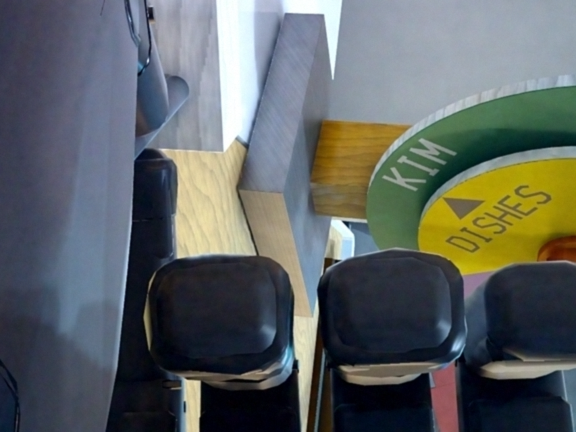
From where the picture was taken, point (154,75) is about 133 mm away.
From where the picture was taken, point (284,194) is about 285 mm away.
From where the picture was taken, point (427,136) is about 282 mm away.
